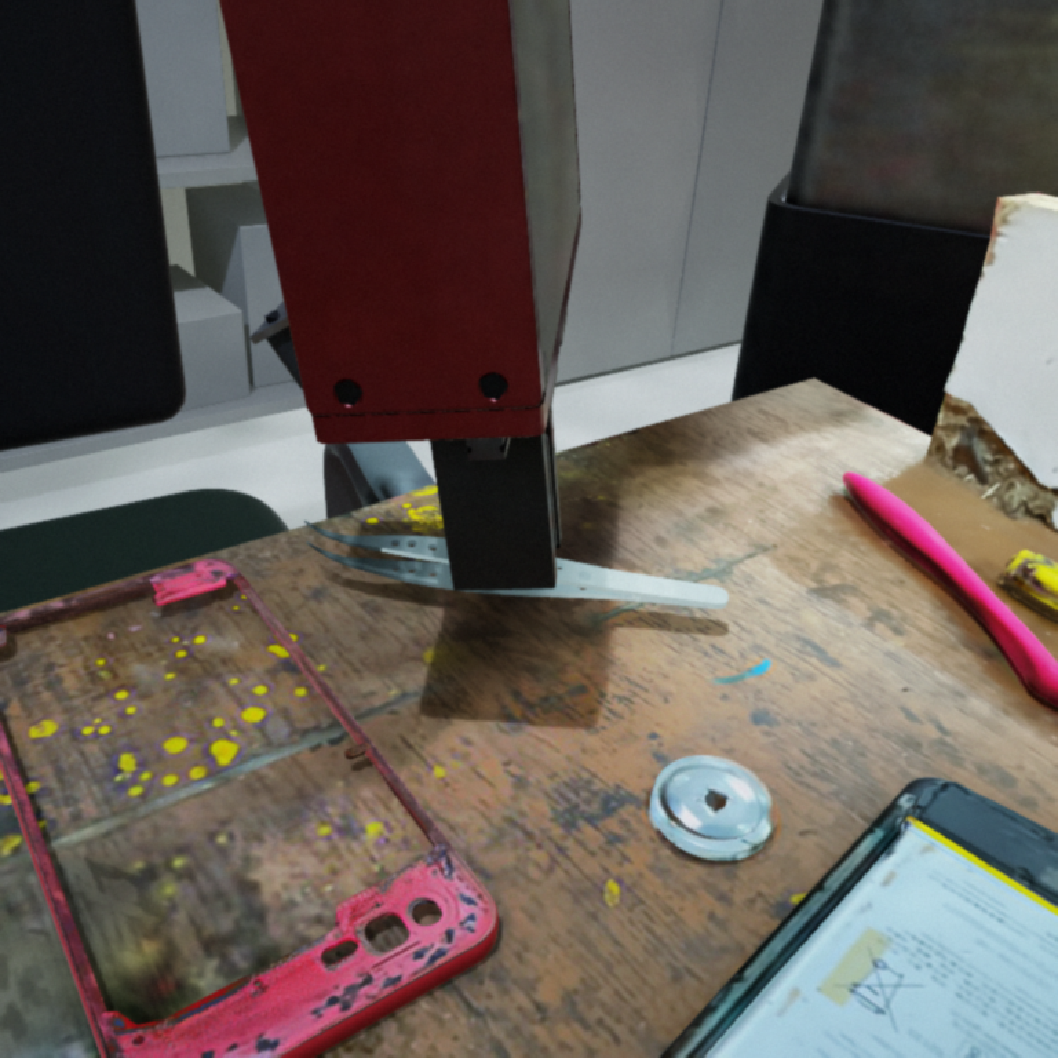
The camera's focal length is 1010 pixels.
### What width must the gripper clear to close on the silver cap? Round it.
~3 cm

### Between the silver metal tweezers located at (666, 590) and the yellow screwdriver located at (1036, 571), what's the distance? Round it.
~13 cm

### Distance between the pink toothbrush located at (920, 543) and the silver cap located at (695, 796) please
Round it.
~14 cm

